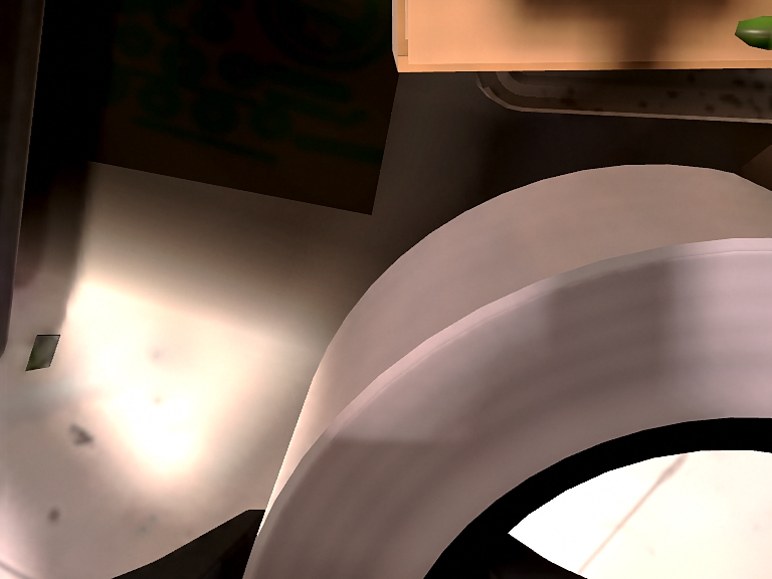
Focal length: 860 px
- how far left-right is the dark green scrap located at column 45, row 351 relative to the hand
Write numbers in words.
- Left one hundred ninety-six millimetres.
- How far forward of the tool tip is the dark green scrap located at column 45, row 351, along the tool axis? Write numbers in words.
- Three hundred sixty millimetres.
